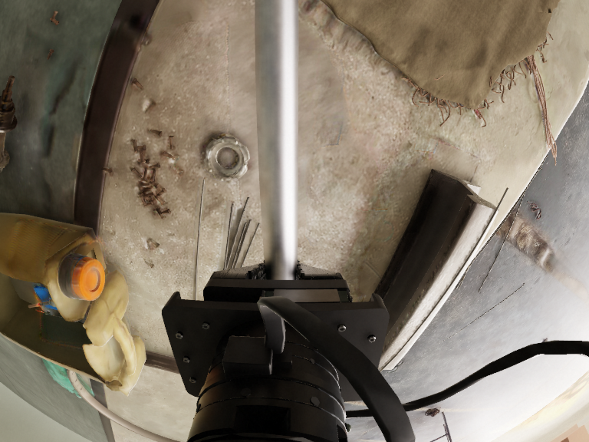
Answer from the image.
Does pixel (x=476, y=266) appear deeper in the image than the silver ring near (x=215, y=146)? yes
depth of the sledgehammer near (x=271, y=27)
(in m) The distance from the camera to the sledgehammer near (x=271, y=27) is 0.119 m.
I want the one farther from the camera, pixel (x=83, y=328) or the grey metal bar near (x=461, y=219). When pixel (x=83, y=328) and the grey metal bar near (x=461, y=219) are compared by camera distance, the farther is pixel (x=83, y=328).
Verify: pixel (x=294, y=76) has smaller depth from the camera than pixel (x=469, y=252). yes
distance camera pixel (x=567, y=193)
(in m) The picture puts pixel (x=567, y=193) at a depth of 0.370 m.
